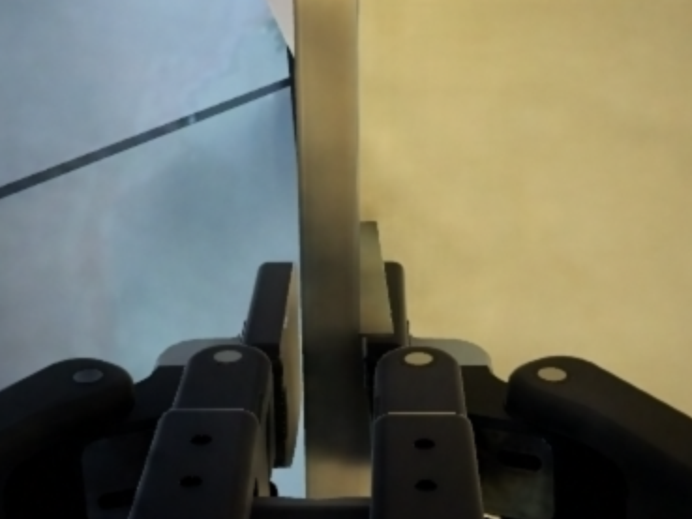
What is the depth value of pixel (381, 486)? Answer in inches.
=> Looks like 4.9 in.
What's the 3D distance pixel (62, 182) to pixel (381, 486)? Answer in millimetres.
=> Roughly 1084 mm in a straight line.
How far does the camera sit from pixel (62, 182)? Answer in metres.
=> I'd say 1.165 m.
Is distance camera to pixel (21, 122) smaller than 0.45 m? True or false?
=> false
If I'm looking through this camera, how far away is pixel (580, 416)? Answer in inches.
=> About 5.8 in.
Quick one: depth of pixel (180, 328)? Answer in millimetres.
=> Pixel (180, 328) sits about 1349 mm away.
